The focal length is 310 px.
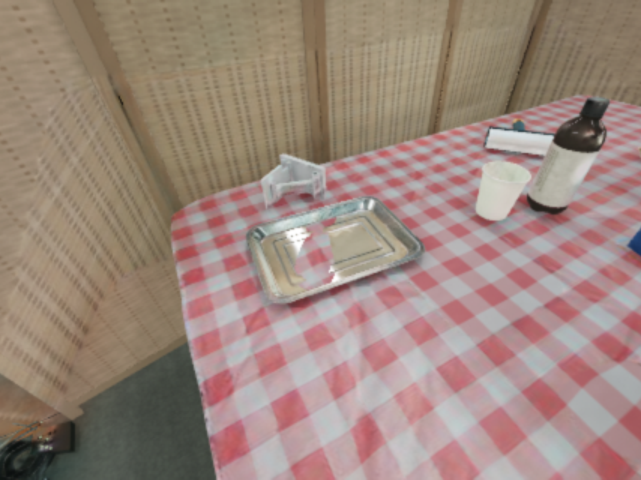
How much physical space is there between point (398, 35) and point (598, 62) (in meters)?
0.781

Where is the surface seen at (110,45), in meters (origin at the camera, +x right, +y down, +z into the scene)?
(-0.439, -0.409, 0.667)

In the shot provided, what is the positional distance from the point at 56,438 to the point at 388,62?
153.0 cm

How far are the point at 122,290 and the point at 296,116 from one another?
2.369ft

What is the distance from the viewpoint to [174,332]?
1.127 metres

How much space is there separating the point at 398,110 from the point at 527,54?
2.217ft

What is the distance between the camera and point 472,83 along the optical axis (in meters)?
1.167

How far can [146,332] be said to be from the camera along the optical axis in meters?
1.051

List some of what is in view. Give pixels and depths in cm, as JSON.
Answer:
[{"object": "dark brown bottle", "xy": [572, 146], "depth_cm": 45.9}, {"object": "white paper cup", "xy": [497, 200], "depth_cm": 51.0}, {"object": "metal tray", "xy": [272, 245], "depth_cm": 51.7}, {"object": "white triangular bracket", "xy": [297, 171], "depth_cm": 61.8}]

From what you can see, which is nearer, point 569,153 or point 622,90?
point 569,153

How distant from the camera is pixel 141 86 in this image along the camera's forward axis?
73.0 centimetres

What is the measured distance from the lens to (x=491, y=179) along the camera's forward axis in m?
0.496

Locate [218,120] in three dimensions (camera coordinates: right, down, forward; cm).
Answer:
(-26.9, -31.9, 83.5)

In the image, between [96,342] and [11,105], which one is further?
[96,342]

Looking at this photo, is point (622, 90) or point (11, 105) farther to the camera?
point (622, 90)

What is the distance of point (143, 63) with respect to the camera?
707mm

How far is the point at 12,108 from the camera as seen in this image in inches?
24.64

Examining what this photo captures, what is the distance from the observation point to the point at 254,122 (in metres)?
0.873
